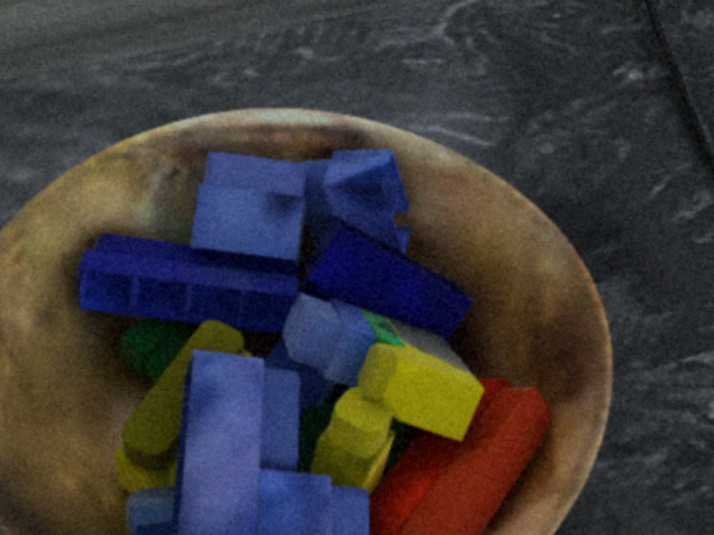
The real-world distance between the short blue brick at (329, 192) and the square blue brick at (243, 207) is approximately 5cm.
The distance from the camera to the dark blue brick at (394, 276) is 64cm.
Subtracting the depth of the spot at (496, 534) from that of the short blue brick at (329, 192) gives 9cm.
In this photo, of the small yellow brick at (361, 422) and the spot at (462, 122), the one closer to the camera is the small yellow brick at (361, 422).
Given the spot at (299, 151) and the yellow toy brick at (416, 391), the farther one from the lens is the spot at (299, 151).
The direct distance between the yellow toy brick at (416, 391) and the spot at (462, 122) works out to 31cm.
Seen from the camera, the square blue brick at (243, 207) lies at a depth of 64cm.
Measured in 3D, the distance from the spot at (519, 507) to the dark blue brick at (394, 276) is 16cm.
